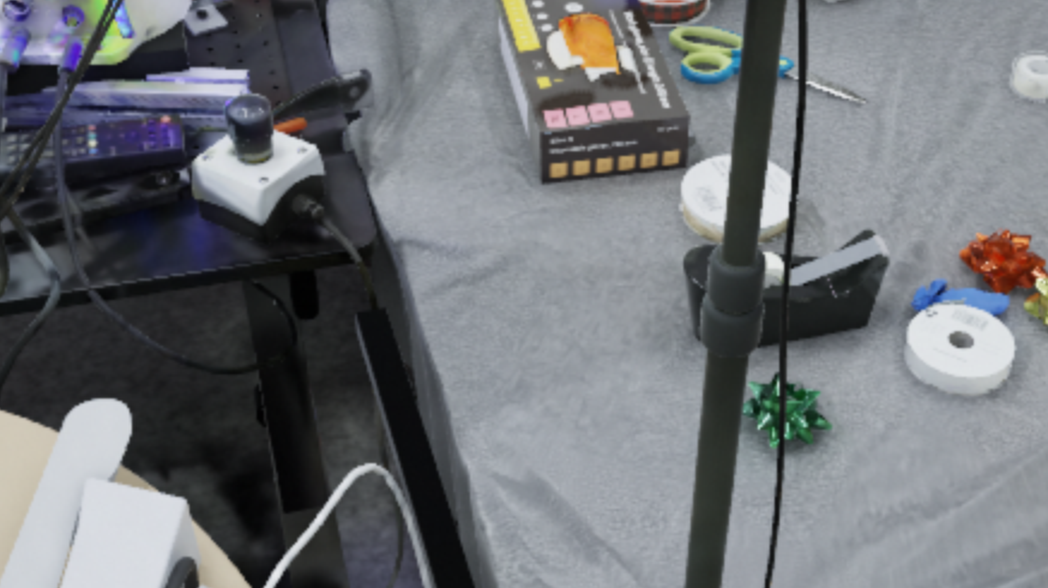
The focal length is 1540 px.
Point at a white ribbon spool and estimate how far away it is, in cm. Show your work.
Pixel: (941, 354)
Endpoints: (911, 319), (1005, 379)
Size in the image = √((1005 - 911)² + (379 - 319)²) = 112 px
Actual size ≈ 8.5 cm
Distance from the camera = focal length × actual size / size in the image = 1540 × 8.5 / 112 = 116.9 cm
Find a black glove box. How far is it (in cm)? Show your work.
Pixel: (564, 109)
Endpoints: (515, 99), (661, 55)
Size in the image = √((661 - 515)² + (99 - 55)²) = 152 px
Actual size ≈ 13.7 cm
Distance from the camera = focal length × actual size / size in the image = 1540 × 13.7 / 152 = 138.8 cm
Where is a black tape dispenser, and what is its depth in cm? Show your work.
Pixel: (838, 301)
Endpoints: (829, 254), (844, 330)
Size in the image = √((844 - 829)² + (330 - 254)²) = 77 px
Actual size ≈ 6.2 cm
Distance from the camera = focal length × actual size / size in the image = 1540 × 6.2 / 77 = 124.0 cm
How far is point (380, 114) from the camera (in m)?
1.382
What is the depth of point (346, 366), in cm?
218.6
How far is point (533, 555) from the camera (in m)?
1.031
